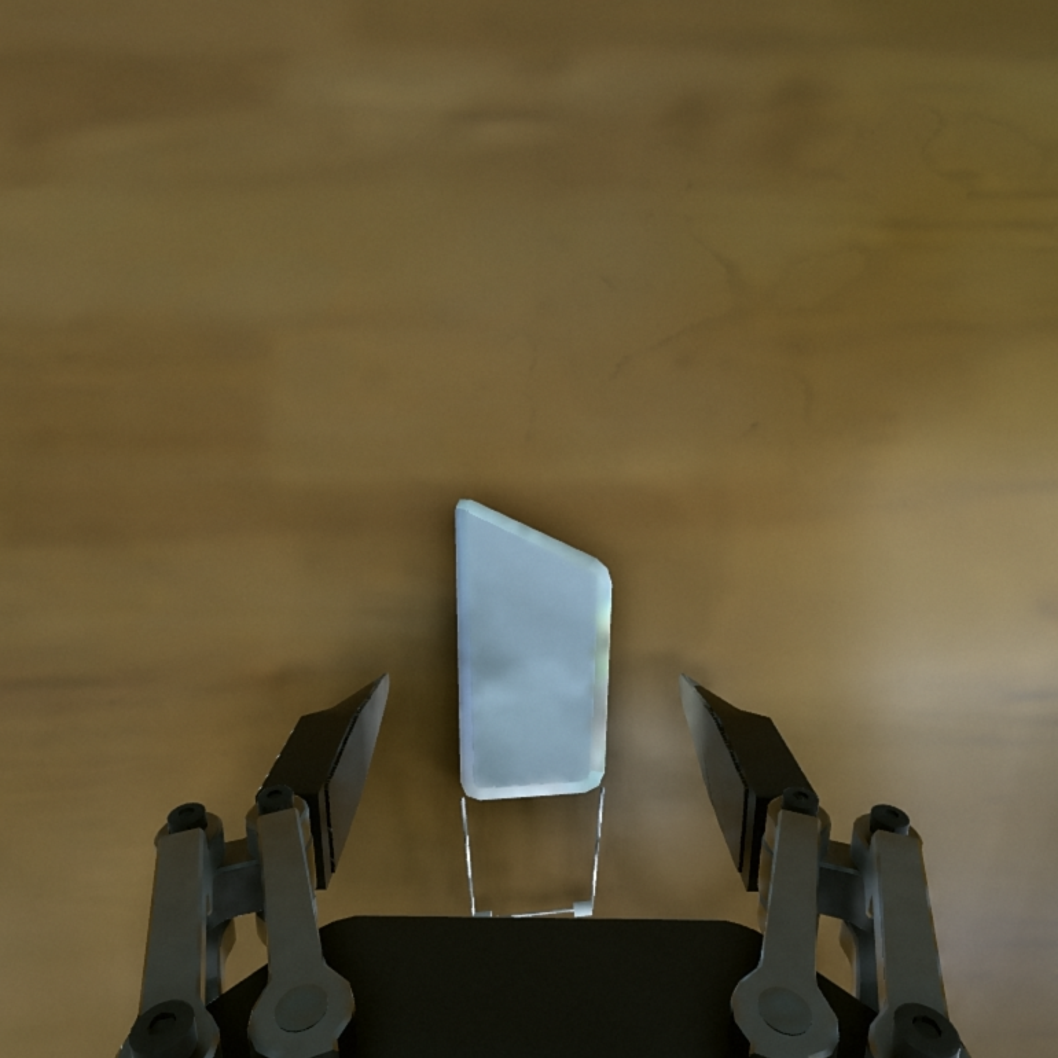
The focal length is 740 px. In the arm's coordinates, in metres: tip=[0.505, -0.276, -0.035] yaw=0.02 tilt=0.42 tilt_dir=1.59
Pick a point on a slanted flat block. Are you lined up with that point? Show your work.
Slanted flat block: at (514, 592)
Where the gripper would land: (533, 675)
Offset right in the picture ≈ -0.005 m
Offset up in the picture ≈ 0.022 m
Picture right, in the arm's axes = (cos(yaw), sin(yaw)) = (cos(0.02), sin(0.02)) = (1.000, 0.020)
Picture up, in the arm's axes = (-sin(yaw), cos(yaw)) = (-0.020, 1.000)
Move = offset right × picture right + offset up × picture up = -0.005 × (1.000, 0.020) + 0.022 × (-0.020, 1.000) = (-0.005, 0.022) m
Goal = tip + move = (0.505, -0.276) + (-0.005, 0.022) = (0.500, -0.254) m
Length of the move = √((-0.005)² + 0.022²) = 0.023 m
Lined up (within 0.02 m)? 0.023 ≥ 0.02, so no
